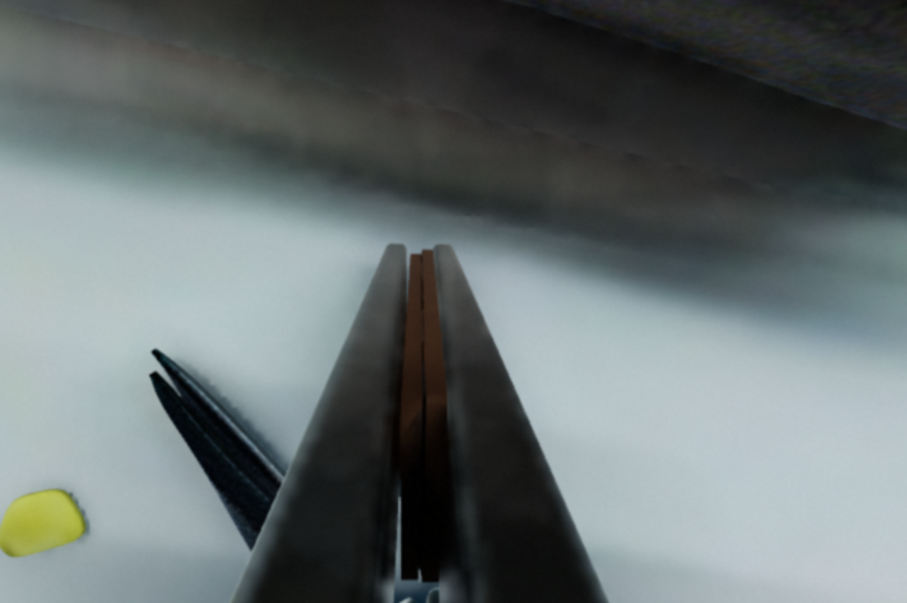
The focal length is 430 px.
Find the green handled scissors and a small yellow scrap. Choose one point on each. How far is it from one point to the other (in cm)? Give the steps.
Green handled scissors: pixel (221, 443), depth ≈ 9.3 cm
Small yellow scrap: pixel (23, 525), depth ≈ 10.0 cm
Difference across the image ≈ 5.4 cm
Depth difference = 10.0 − 9.3 = 0.7 cm
Straight-line distance = √(difference across the image² + depth difference²) = √(5.4² + 0.7²) = 5.4 cm
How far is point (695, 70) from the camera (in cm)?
8.9
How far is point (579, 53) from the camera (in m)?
0.09
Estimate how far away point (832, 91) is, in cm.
8.0
